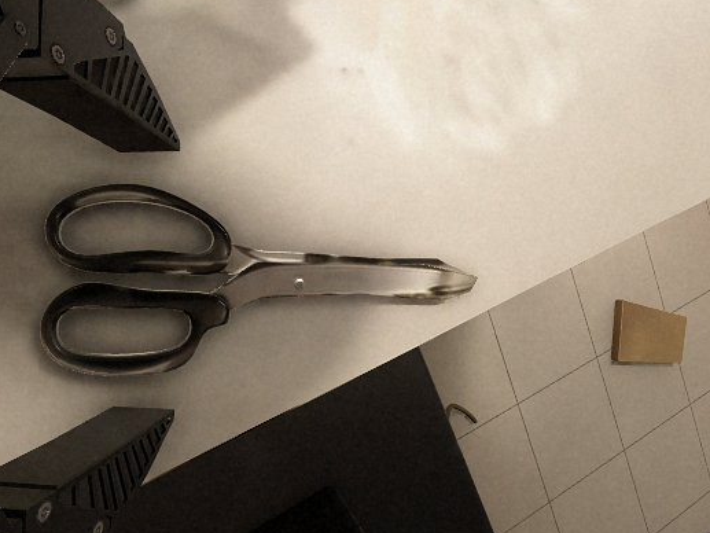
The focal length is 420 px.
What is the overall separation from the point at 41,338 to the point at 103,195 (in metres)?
0.07

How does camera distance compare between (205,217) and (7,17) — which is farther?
(205,217)

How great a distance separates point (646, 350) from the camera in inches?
51.66

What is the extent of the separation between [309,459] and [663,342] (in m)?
1.23

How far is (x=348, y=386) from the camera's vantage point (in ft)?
2.09

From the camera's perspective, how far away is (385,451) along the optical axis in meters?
0.66

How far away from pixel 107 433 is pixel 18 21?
4.96 inches

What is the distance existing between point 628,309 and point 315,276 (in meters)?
1.35

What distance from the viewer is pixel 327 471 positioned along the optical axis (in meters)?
0.62

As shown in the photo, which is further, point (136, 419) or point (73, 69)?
point (136, 419)

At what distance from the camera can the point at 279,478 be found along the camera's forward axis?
1.964ft

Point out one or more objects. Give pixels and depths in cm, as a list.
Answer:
- black handled scissors (330, 280): 21.3 cm

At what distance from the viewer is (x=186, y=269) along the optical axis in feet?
0.61

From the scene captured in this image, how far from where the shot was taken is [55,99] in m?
0.12

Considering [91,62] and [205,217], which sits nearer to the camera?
[91,62]

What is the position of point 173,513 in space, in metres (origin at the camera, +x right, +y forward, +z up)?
(-0.243, 0.548, -0.329)

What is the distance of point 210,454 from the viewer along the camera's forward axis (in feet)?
1.86

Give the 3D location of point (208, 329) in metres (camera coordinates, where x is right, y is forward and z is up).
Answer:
(-0.068, 0.190, -0.029)
